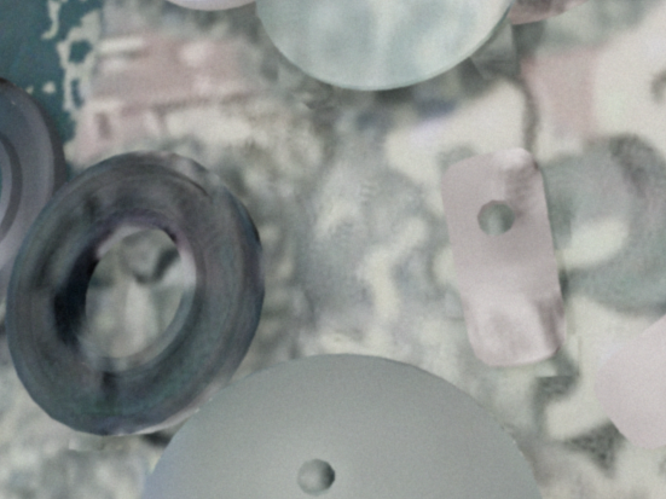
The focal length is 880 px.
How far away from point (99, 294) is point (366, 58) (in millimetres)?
66

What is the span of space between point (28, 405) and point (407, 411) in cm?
9.9

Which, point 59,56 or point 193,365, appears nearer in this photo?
point 193,365

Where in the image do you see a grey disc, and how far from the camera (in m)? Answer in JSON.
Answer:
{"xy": [403, 439], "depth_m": 0.091}

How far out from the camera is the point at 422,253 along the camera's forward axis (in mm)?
140

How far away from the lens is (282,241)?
0.151 meters

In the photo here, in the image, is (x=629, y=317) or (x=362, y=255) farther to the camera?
(x=362, y=255)

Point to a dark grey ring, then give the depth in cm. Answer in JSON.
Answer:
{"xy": [33, 331], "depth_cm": 15.5}

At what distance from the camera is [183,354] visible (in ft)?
0.463

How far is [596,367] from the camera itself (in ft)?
0.408

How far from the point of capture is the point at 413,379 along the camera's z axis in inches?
3.55

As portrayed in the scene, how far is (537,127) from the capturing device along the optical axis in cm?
13.7

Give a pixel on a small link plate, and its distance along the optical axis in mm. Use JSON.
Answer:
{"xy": [527, 294], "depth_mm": 128}

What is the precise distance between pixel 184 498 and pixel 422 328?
5.4 centimetres

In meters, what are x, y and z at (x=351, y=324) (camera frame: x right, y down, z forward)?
(0.003, 0.012, 0.141)

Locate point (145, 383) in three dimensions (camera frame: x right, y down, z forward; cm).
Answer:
(-3.0, 2.2, 14.3)

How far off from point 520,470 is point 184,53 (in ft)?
0.351

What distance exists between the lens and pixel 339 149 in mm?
150

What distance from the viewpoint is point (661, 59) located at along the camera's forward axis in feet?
0.430

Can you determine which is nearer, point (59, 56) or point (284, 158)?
point (284, 158)
